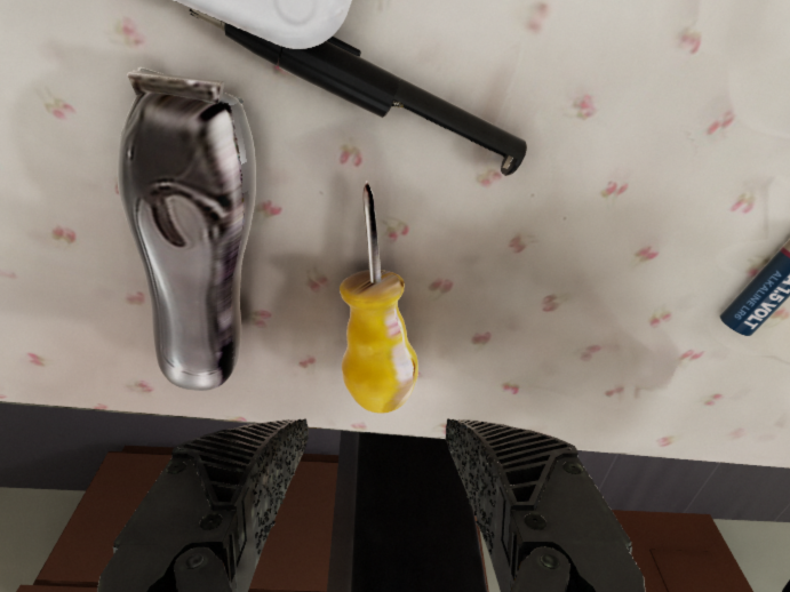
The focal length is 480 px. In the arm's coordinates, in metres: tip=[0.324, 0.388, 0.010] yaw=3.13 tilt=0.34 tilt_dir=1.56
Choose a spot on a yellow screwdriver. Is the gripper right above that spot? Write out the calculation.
Yellow screwdriver: pixel (370, 324)
Spot straight below the gripper: (377, 388)
Offset right in the image ≈ -0.002 m
Offset up in the image ≈ 0.027 m
Image right, in the arm's axes = (cos(yaw), sin(yaw)) = (cos(3.13), sin(3.13)) = (-1.000, 0.012)
Image up, in the arm's axes = (-sin(yaw), cos(yaw)) = (-0.012, -1.000)
Move = offset right · image right + offset up · image up = -0.002 · (-1.000, 0.012) + 0.027 · (-0.012, -1.000) = (0.002, -0.027) m
New position = tip + move = (0.324, 0.388) + (0.002, -0.027) = (0.326, 0.361) m
Length of the move = √(0.002² + (-0.027)²) = 0.027 m
Lined up (within 0.02 m)? 0.027 ≥ 0.02, so no
